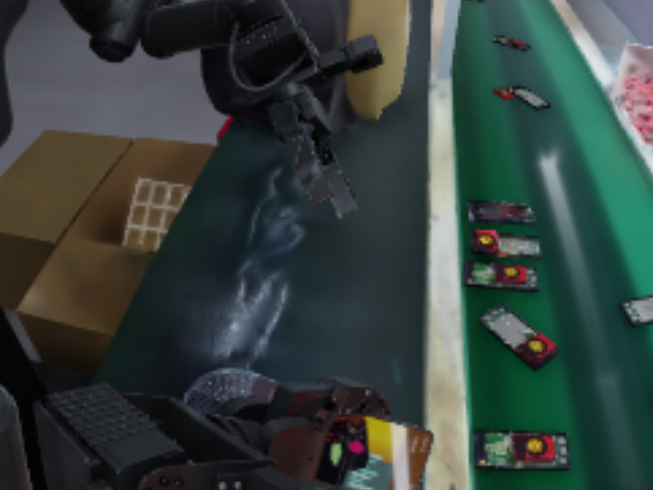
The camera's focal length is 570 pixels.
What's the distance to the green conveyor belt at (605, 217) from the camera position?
~921mm
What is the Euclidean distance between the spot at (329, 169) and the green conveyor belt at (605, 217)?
~526mm
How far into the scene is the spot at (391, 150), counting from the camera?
~1063mm
